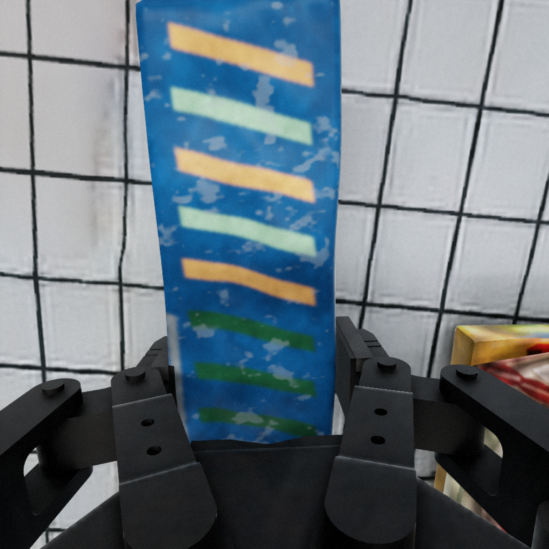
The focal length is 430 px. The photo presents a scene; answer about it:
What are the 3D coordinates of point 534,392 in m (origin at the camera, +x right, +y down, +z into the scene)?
(0.110, 0.050, 0.183)

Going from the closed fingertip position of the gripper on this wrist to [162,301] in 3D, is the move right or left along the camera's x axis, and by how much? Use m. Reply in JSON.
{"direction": "left", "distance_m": 0.050}

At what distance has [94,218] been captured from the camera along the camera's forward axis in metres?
0.195

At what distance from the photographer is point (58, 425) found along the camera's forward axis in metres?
0.097

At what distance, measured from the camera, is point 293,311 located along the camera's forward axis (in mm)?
117

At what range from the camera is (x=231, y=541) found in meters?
0.062

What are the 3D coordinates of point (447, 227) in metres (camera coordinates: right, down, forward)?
(0.081, -0.022, 0.202)

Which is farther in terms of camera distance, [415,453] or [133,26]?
[415,453]

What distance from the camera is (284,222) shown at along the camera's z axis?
0.111 metres

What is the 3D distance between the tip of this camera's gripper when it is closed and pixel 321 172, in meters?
0.070

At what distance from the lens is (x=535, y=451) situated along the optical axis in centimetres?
8.2

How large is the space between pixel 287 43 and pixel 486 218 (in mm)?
142

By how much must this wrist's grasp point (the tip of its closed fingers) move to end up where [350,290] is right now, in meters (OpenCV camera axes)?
(0.040, -0.019, 0.054)

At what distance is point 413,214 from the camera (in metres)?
0.200

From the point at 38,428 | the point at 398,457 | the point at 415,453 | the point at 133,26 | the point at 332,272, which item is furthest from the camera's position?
the point at 415,453

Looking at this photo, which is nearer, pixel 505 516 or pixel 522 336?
pixel 505 516

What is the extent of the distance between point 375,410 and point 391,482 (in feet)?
0.075

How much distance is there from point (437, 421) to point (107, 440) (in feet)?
0.265

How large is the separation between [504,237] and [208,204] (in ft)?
0.517

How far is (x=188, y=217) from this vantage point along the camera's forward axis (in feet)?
0.358

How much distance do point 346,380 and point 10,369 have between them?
0.172 metres

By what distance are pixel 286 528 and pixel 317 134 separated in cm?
8.4

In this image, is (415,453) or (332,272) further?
(415,453)

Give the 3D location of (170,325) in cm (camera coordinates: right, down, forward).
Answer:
(-2.8, 1.4, 11.6)

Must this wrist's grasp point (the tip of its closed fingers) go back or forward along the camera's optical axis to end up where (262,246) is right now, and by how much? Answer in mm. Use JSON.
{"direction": "back", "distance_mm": 41}

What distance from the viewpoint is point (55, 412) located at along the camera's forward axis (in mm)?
96

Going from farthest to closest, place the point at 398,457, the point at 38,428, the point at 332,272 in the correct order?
the point at 332,272 > the point at 38,428 > the point at 398,457
